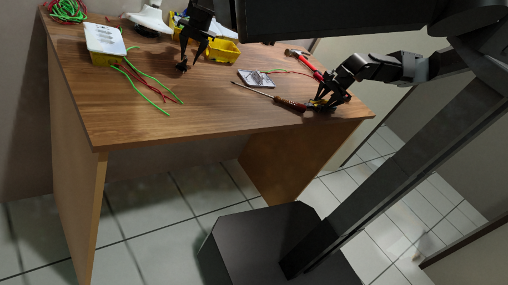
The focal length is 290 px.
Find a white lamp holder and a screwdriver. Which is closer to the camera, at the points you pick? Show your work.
White lamp holder: pixel (146, 19), depth: about 81.9 cm
Screwdriver: pixel (300, 109), depth: about 91.6 cm
Comparison: 81.9 < 91.6
Answer: white lamp holder
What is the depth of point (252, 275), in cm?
111.0
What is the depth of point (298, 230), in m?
1.370
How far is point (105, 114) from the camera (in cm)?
58.0
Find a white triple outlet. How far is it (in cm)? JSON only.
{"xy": [107, 53], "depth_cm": 65.0}
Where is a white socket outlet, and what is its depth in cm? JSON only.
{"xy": [255, 79], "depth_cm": 95.0}
